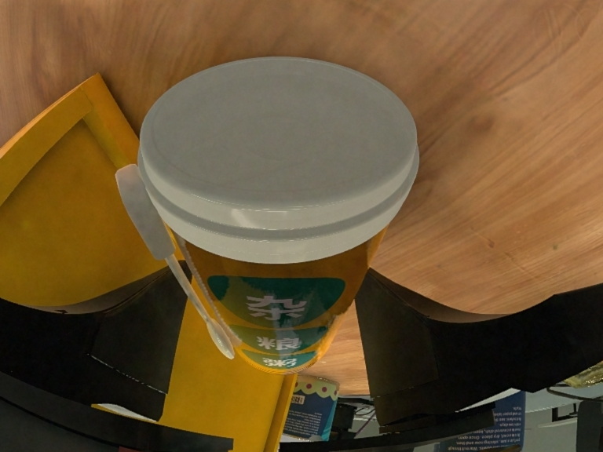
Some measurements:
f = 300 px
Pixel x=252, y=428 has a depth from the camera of 25 centimetres.
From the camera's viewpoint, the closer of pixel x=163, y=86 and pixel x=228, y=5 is pixel x=228, y=5.
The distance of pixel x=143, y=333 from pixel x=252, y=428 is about 22 centimetres.
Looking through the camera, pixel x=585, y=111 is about 7 centimetres away.
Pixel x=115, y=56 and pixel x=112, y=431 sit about 13 centimetres from each other.
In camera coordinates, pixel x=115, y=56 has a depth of 9 centimetres.
